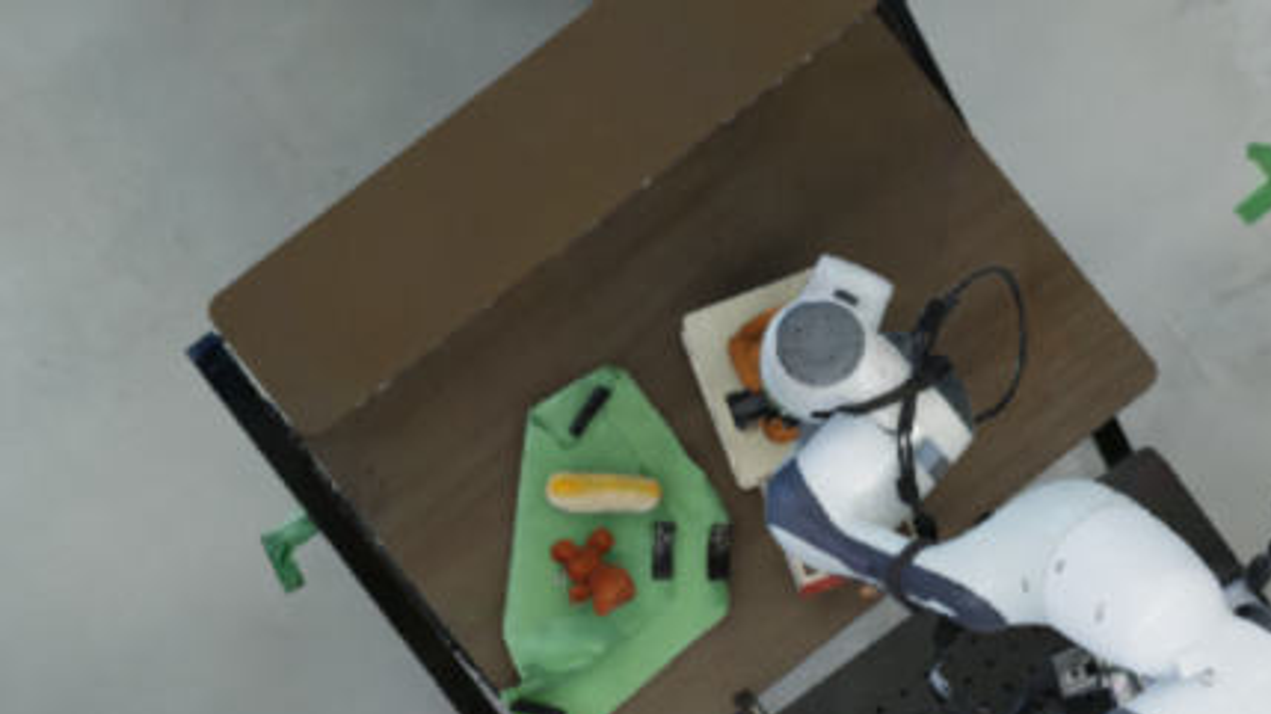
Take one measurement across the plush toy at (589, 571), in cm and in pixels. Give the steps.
Actual span ~ 6.6 cm
Edges: (577, 546), (609, 613)
Apparent span = sqrt((609 - 577)**2 + (613 - 546)**2) = 74 px
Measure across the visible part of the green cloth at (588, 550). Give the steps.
Actual span ~ 18.8 cm
Edges: (512, 543), (728, 564)
Apparent span = sqrt((728 - 512)**2 + (564 - 543)**2) = 217 px
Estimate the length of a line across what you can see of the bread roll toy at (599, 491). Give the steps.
Actual span ~ 10.0 cm
Edges: (545, 491), (660, 491)
Apparent span = 660 - 545 = 115 px
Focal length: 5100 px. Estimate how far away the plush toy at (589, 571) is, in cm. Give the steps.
Depth = focal length * actual span / apparent span = 5100 * 6.6 / 74 = 454.9 cm
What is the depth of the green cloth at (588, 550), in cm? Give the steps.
Depth = focal length * actual span / apparent span = 5100 * 18.8 / 217 = 441.8 cm
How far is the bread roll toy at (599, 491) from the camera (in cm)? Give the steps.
Depth = focal length * actual span / apparent span = 5100 * 10.0 / 115 = 443.5 cm
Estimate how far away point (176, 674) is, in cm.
511.6
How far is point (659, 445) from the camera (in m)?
4.44
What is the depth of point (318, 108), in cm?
517.4
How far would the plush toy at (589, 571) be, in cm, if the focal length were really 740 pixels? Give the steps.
Depth = focal length * actual span / apparent span = 740 * 6.6 / 74 = 66.0 cm
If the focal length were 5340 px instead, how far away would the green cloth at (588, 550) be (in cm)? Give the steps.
Depth = focal length * actual span / apparent span = 5340 * 18.8 / 217 = 462.6 cm
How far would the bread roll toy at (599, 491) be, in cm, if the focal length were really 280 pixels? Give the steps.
Depth = focal length * actual span / apparent span = 280 * 10.0 / 115 = 24.3 cm
